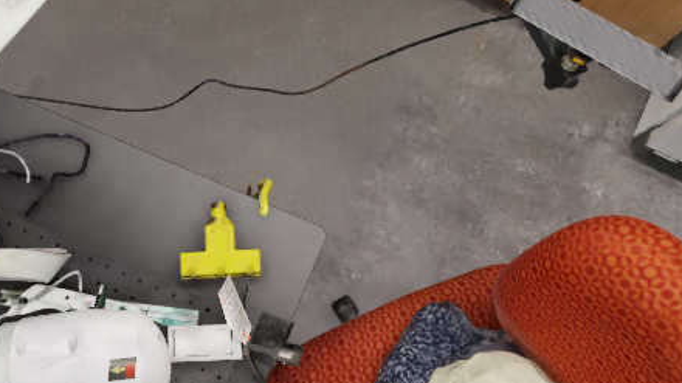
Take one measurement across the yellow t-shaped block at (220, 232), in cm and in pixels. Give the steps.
Physical size ≈ 10.8 cm
Opposite edges: (220, 201), (220, 277)
Size in pixels = 277 − 201 = 76 px
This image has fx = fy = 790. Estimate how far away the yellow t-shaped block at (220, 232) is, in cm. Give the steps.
Distance = focal length × physical size ÷ size in pixels = 790 × 10.8 ÷ 76 = 112.3 cm
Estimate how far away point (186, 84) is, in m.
1.945
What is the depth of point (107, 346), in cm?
67.3
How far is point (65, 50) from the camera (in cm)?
197.2
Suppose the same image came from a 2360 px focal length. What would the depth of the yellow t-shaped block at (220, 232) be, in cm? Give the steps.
Distance = focal length × physical size ÷ size in pixels = 2360 × 10.8 ÷ 76 = 335.4 cm
